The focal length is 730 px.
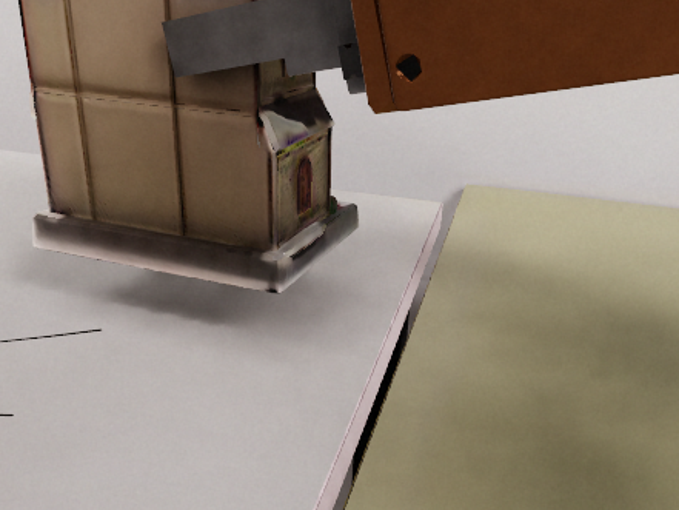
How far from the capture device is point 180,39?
0.732 ft

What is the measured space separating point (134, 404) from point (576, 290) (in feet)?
0.706

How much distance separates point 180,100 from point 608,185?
34.0 cm

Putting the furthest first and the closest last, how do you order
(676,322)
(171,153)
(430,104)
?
1. (676,322)
2. (171,153)
3. (430,104)

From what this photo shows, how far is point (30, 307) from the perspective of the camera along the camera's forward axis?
288 millimetres

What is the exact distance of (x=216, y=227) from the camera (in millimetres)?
250

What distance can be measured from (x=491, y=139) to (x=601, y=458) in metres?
0.312

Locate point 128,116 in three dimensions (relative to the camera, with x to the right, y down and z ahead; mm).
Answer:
(-69, -45, 248)

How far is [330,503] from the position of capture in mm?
204

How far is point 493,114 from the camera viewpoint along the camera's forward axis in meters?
0.494

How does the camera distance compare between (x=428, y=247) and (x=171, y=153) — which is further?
(x=428, y=247)

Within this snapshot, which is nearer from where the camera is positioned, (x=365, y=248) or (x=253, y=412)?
(x=253, y=412)

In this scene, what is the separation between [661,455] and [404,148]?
0.328m

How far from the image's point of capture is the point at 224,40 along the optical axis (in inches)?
8.51

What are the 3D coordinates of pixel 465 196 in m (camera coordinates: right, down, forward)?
(0.084, -0.038, 0.486)

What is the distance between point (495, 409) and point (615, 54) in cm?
14.4

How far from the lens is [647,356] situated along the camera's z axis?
0.940 feet

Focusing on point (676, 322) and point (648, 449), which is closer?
point (648, 449)

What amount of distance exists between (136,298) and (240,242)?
2.92 inches

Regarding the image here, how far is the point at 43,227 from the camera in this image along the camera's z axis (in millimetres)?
271

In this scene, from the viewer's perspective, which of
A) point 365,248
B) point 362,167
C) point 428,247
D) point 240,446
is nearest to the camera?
point 240,446

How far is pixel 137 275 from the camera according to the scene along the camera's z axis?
1.055 ft

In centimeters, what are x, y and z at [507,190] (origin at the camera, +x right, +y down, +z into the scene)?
(11.6, -4.4, 50.4)
